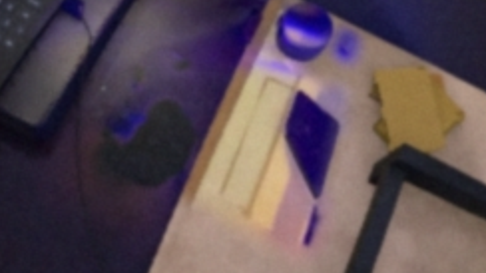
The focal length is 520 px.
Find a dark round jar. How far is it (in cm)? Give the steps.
Location: (307, 26)
Opposite edges: (291, 58), (317, 6)
Span in pixels = √((317 − 291)² + (58 − 6)²) = 58 px
Real span ≈ 6.6 cm
Distance = focal length × real span ÷ span in pixels = 520 × 6.6 ÷ 58 = 59.2 cm
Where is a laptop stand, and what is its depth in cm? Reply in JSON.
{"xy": [36, 98], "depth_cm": 45.8}
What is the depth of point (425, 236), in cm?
54.1
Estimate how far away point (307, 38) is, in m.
0.56
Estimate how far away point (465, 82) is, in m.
0.65
